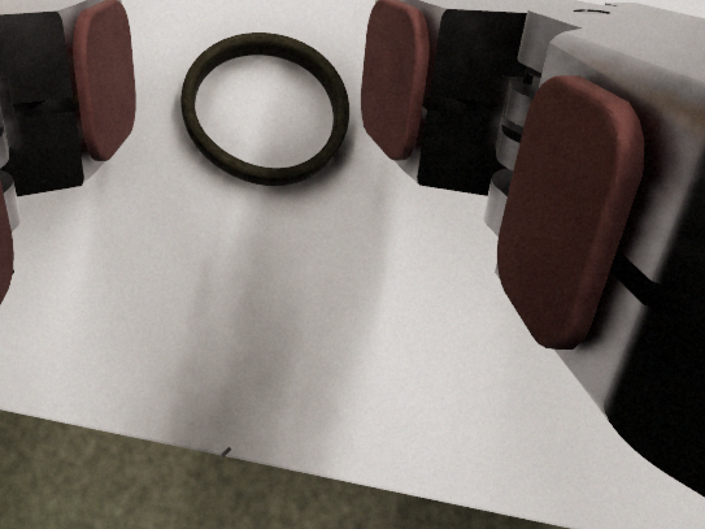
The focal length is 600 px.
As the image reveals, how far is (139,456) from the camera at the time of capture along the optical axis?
682 mm

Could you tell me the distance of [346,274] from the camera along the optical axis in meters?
0.170

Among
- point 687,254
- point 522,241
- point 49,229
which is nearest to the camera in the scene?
point 687,254

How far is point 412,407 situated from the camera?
0.169 m

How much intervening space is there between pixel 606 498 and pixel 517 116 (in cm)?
12.0

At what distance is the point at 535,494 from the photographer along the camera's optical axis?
0.173 metres

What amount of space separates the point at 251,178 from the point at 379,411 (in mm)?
71

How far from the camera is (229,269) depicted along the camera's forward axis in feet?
0.534

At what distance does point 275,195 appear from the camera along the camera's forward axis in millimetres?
168

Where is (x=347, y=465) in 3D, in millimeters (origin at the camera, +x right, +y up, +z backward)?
(-3, -53, -164)

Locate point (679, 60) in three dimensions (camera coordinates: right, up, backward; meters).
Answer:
(0.033, 0.021, -0.068)

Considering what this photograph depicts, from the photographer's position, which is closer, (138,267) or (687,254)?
(687,254)

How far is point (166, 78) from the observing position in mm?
165

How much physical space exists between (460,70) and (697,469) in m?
0.071

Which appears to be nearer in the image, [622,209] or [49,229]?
[622,209]

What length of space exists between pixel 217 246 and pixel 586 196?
113 millimetres

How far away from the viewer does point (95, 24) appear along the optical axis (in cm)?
10.4
